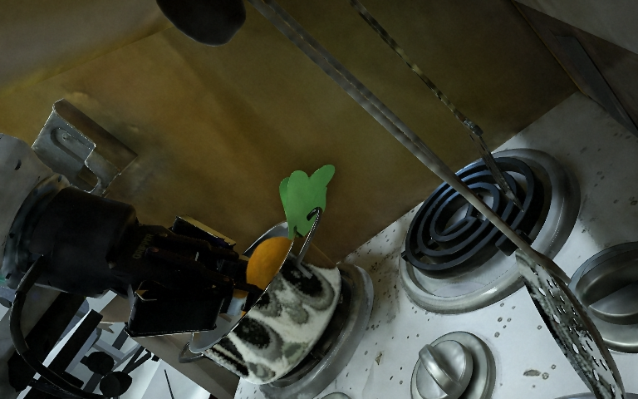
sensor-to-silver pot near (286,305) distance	29.3 centimetres
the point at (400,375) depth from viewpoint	25.5 centimetres
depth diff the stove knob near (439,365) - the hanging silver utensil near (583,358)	9.0 centimetres
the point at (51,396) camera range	55.8 centimetres
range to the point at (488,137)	33.6 centimetres
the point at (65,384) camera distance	25.4 centimetres
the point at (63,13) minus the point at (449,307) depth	-12.1 centimetres
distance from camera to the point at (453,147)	34.4 centimetres
